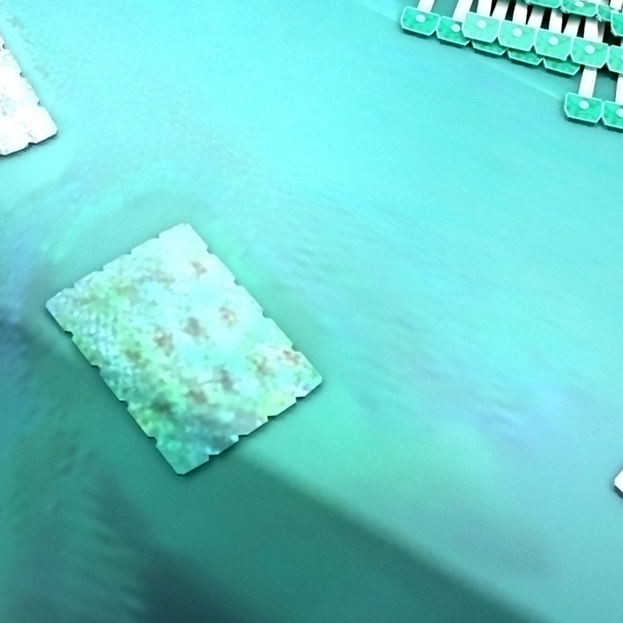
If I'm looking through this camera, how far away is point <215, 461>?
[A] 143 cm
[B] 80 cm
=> B
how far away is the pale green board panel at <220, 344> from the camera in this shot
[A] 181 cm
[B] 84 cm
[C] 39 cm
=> B
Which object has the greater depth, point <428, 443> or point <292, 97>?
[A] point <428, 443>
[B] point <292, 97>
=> B
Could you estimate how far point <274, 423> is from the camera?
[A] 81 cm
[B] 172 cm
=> A
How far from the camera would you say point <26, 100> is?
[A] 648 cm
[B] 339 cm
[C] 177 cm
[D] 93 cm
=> D
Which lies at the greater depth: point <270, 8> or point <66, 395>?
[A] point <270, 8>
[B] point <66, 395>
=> A
